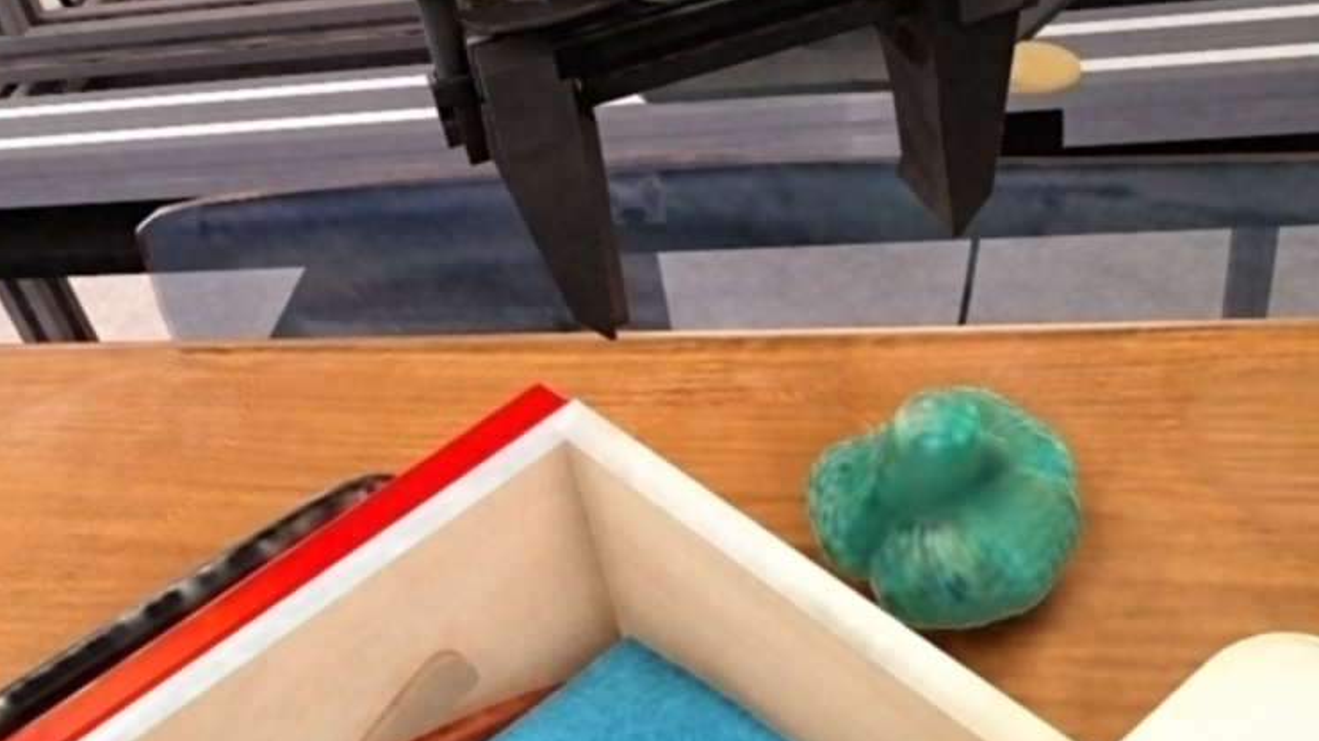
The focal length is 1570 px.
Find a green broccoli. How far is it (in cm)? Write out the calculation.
Position in the image: (929, 533)
Edges: (849, 578), (1064, 444)
Size in the image = √((1064 - 849)² + (578 - 444)²) = 253 px
Physical size ≈ 4.7 cm
Distance = focal length × physical size / size in the image = 1570 × 4.7 / 253 = 29.2 cm
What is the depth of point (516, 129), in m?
0.242
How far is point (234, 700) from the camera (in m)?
0.212
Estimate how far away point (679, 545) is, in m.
0.216
